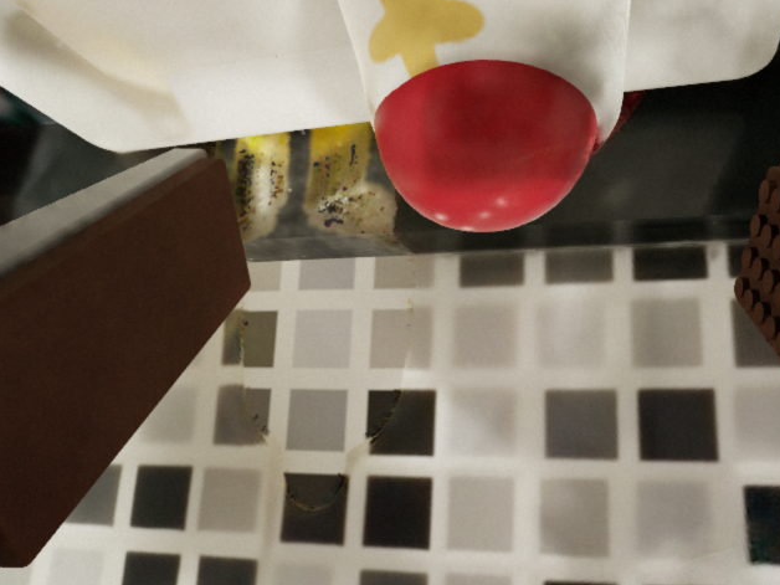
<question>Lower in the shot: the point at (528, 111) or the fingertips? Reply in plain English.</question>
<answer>In the shot, the fingertips appear lower than the point at (528, 111).</answer>
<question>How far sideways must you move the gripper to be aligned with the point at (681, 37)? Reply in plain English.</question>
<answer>The left/right gap between the gripper fingers and the point at (681, 37) measures 6 cm right.</answer>
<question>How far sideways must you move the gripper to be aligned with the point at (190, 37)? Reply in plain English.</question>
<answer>The left/right gap between the gripper fingers and the point at (190, 37) measures 10 cm left.</answer>
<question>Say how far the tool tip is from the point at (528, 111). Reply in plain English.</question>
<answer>Straight-line range from the fingertips to the point at (528, 111): 3 cm.</answer>
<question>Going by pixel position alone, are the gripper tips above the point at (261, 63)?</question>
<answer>No.</answer>
